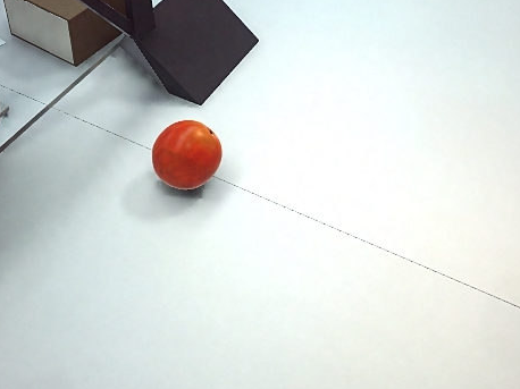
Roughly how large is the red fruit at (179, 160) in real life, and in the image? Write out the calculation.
Physical size: about 7.6 cm
Edge pixels: (161, 179), (211, 129)
Size in pixels = sqrt((211 - 161)^2 + (179 - 129)^2) = 71 px
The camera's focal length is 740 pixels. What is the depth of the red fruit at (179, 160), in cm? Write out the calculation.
Distance = focal length * physical size / size in pixels = 740 * 7.6 / 71 = 79.2 cm
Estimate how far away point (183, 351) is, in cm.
69.2
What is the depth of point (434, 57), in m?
1.035
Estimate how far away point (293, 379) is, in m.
0.684
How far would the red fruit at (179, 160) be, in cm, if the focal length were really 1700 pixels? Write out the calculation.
Distance = focal length * physical size / size in pixels = 1700 * 7.6 / 71 = 182.0 cm
